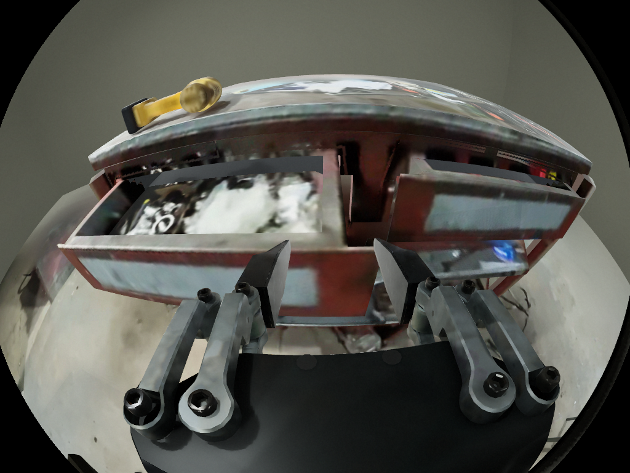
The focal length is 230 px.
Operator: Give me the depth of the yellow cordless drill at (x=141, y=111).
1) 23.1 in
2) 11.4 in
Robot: 2
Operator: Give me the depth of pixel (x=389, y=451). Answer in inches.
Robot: 1.0 in
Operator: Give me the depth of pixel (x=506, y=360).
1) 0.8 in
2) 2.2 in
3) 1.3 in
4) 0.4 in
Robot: 3
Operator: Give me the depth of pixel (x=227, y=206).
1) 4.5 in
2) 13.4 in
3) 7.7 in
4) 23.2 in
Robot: 2
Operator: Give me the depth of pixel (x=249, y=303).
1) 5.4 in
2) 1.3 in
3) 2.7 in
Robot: 3
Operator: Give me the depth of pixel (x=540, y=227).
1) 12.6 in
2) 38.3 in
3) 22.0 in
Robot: 1
